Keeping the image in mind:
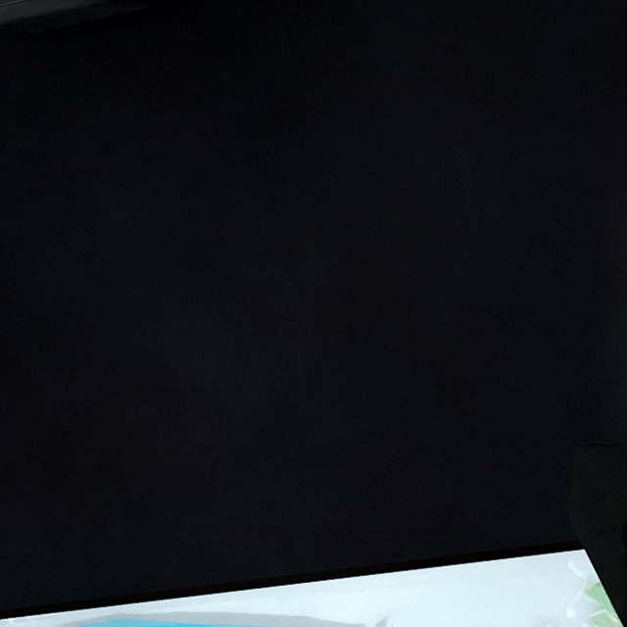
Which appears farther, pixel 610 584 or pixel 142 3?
pixel 142 3

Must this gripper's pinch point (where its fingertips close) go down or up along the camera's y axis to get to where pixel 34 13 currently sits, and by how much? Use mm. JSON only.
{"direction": "up", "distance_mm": 408}

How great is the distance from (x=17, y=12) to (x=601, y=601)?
0.81 metres

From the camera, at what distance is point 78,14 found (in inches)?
28.34

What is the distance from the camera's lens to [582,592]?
0.27 metres

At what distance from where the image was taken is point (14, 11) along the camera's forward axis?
0.63 meters

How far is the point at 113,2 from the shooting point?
0.69m

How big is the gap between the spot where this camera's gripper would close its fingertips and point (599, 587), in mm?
258

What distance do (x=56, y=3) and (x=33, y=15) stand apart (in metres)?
0.06

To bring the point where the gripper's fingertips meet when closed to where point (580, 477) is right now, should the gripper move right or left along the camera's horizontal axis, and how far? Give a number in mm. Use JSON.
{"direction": "right", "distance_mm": 50}

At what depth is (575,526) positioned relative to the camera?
0.09 meters

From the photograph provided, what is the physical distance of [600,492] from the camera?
7.9 centimetres

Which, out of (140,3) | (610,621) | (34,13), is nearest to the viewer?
(610,621)

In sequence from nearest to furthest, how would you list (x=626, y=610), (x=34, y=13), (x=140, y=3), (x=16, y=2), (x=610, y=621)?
(x=626, y=610) < (x=610, y=621) < (x=16, y=2) < (x=34, y=13) < (x=140, y=3)

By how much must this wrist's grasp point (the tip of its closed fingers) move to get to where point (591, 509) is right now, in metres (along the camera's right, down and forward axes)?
(0.050, 0.002, -0.006)

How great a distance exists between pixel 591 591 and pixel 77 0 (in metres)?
0.78

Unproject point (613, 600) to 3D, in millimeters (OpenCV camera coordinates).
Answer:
(43, 41, 75)

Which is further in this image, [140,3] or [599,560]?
[140,3]

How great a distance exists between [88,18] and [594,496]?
2.956ft

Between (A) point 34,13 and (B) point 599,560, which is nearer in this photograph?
(B) point 599,560

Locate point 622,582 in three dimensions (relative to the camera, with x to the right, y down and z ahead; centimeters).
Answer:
(4.3, 3.8, 7.3)

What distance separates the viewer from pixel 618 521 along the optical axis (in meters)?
0.07

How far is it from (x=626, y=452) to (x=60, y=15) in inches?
33.42

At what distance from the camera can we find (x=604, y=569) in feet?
0.26

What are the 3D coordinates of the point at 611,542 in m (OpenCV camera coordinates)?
(0.044, 0.033, 0.076)

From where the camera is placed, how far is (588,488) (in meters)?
0.08
